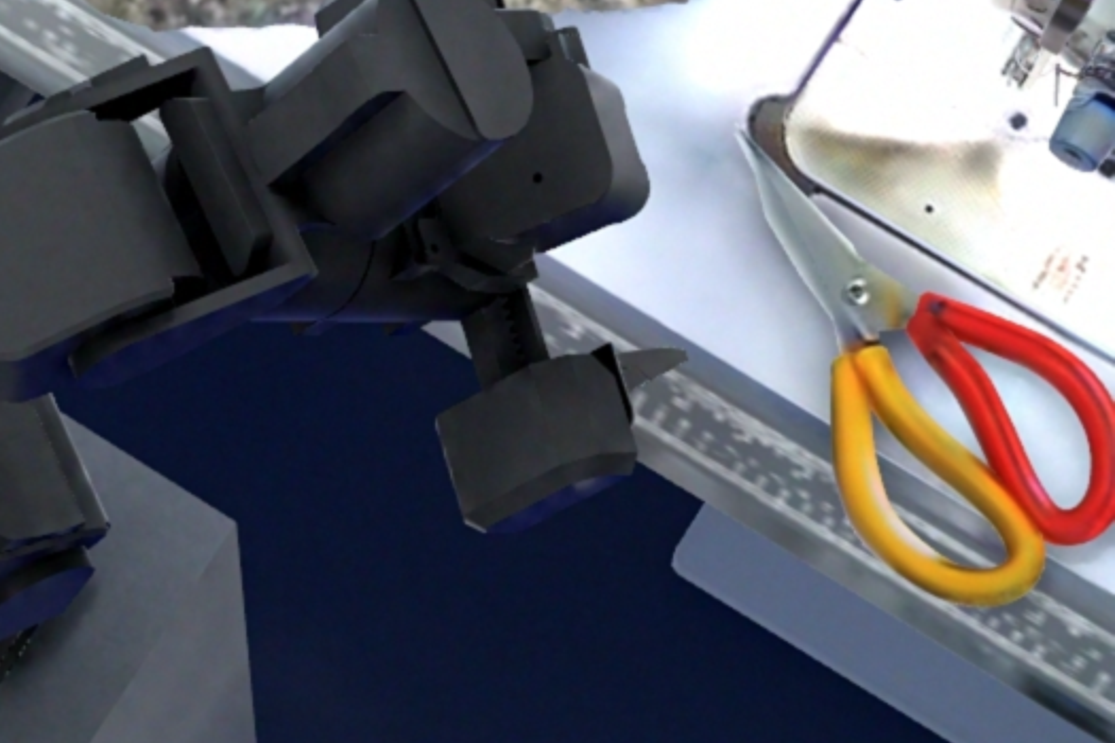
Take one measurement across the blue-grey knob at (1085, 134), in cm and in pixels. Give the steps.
Real size ≈ 2.6 cm
Opposite edges: (1069, 167), (1102, 102)
Size in pixels = √((1102 - 1069)² + (167 - 102)²) = 73 px
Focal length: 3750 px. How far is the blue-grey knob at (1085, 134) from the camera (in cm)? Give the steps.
Depth = focal length × real size / size in pixels = 3750 × 2.6 / 73 = 133.6 cm
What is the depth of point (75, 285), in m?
1.054
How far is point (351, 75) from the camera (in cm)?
104.9
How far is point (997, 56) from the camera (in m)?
1.452
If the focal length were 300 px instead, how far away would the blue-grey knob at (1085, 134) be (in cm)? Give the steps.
Depth = focal length × real size / size in pixels = 300 × 2.6 / 73 = 10.7 cm
